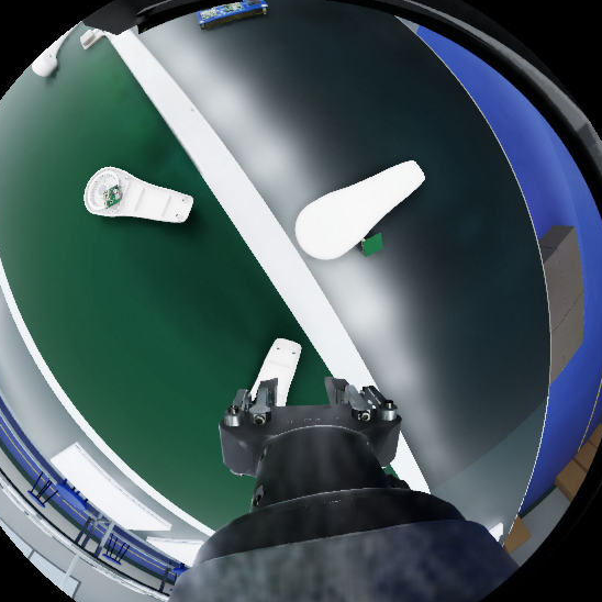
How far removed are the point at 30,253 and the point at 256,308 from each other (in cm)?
43.1

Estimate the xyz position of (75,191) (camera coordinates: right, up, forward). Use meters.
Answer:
(-0.323, 0.166, 0.225)

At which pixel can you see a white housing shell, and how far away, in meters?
[327, 216], 0.235 meters

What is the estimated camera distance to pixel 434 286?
0.279m

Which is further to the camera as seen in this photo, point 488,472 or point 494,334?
point 488,472

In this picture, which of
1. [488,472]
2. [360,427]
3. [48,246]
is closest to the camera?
[360,427]

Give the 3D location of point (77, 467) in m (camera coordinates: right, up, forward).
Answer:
(-0.533, -0.394, 0.313)

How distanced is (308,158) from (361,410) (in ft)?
0.818

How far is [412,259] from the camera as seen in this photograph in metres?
0.271

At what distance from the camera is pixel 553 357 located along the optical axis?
987 millimetres

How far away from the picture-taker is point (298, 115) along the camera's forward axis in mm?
230

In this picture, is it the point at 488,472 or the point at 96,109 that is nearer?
the point at 96,109

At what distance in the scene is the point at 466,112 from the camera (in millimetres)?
228

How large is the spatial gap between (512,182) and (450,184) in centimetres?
13.9

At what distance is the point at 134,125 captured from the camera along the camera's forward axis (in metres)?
0.216

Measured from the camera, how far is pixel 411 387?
1.007 ft

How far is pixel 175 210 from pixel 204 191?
0.040 meters

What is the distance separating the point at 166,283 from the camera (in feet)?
0.864
